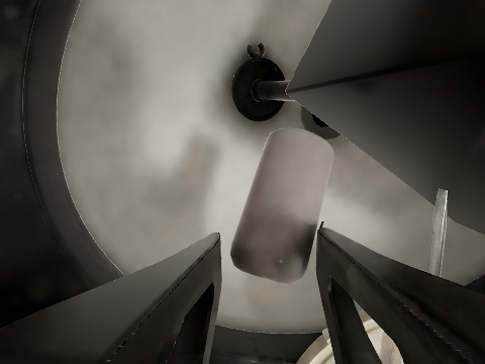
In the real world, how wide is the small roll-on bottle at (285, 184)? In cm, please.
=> Just about 2.7 cm.
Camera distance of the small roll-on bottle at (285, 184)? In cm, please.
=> It's 9.5 cm away.
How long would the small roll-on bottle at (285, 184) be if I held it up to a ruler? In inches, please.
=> Around 2.1 in long.
